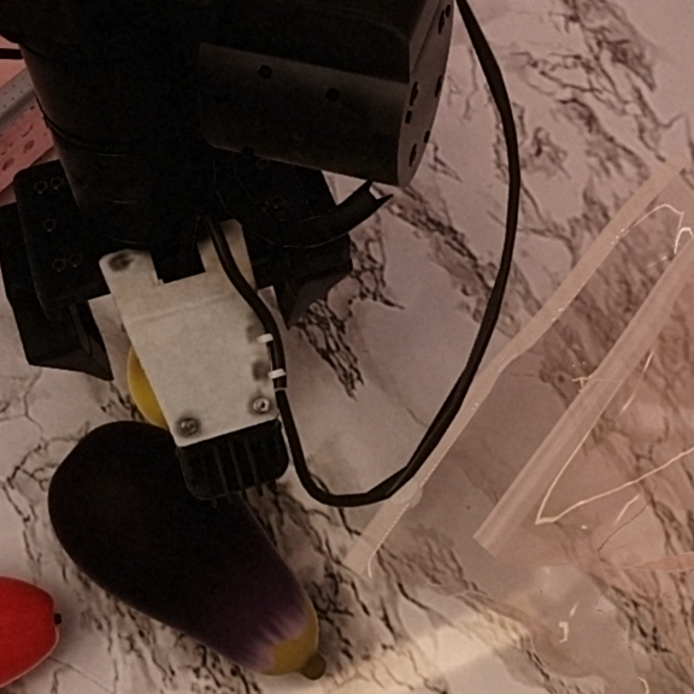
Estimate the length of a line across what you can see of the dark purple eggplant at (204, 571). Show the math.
Actual size ≈ 14.5 cm
Opposite edges: (70, 451), (321, 676)
Apparent size = √((321 - 70)² + (676 - 451)²) = 337 px
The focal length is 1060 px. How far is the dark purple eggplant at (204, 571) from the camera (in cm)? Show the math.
Depth = focal length · actual size / apparent size = 1060 · 14.5 / 337 = 45.6 cm
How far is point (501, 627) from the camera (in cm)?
49.2
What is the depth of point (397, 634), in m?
0.486
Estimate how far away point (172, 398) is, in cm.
35.1
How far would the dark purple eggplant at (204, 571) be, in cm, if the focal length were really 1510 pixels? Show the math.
Depth = focal length · actual size / apparent size = 1510 · 14.5 / 337 = 65.0 cm
